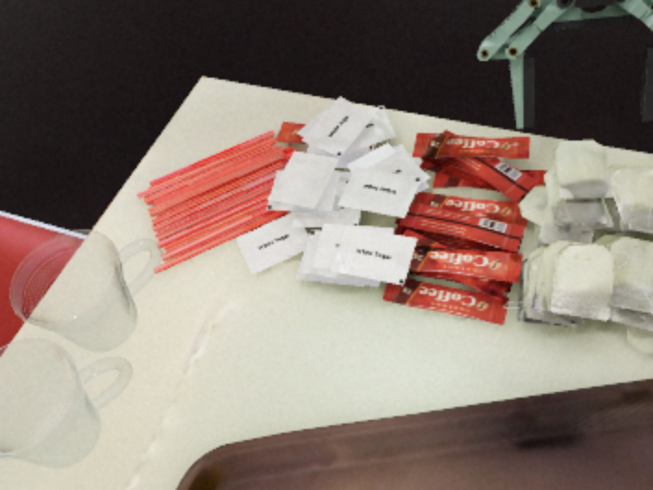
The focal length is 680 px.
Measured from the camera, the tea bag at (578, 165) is 53.2cm away.
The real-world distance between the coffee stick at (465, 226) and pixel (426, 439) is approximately 17.1cm.
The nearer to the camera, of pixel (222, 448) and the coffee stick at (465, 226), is pixel (222, 448).
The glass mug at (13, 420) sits 49.6cm from the camera.
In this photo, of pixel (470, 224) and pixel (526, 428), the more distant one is pixel (470, 224).
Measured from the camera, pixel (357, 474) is 45.6cm away.
